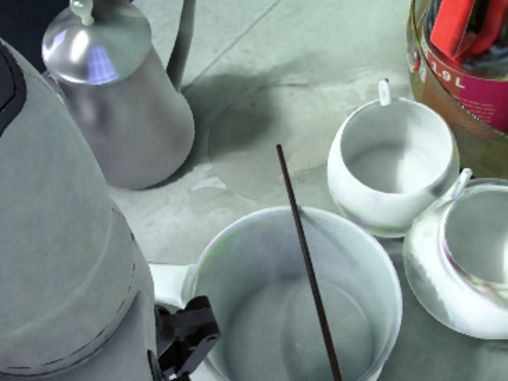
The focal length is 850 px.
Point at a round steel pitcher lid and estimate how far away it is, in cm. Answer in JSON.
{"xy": [86, 53], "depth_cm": 63.7}
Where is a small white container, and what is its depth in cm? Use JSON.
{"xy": [385, 142], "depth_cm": 75.5}
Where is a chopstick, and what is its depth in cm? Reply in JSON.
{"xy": [335, 366], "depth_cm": 57.0}
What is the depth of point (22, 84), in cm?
25.2
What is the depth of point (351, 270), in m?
0.678
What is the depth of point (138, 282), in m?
0.358
